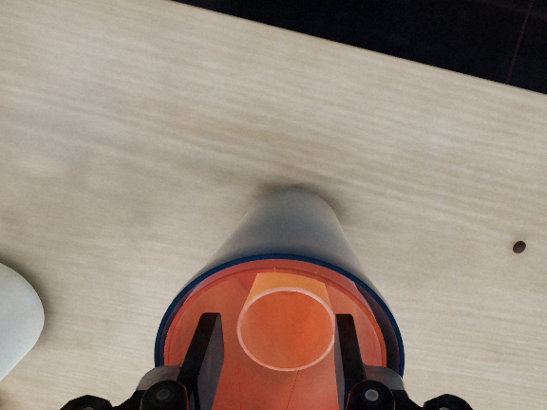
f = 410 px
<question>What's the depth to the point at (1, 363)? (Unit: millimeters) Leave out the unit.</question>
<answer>237</answer>
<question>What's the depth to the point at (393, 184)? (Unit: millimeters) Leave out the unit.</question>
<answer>237</answer>
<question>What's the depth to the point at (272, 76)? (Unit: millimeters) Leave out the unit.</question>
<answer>223</answer>
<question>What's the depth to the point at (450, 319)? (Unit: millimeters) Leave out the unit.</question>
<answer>262</answer>
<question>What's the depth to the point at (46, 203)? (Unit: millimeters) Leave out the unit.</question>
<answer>257</answer>
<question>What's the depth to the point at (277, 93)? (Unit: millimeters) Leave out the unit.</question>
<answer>226</answer>
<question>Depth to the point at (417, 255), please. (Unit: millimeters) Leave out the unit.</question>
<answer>250</answer>
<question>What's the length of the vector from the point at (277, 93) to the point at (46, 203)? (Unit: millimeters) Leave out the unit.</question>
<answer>155</answer>
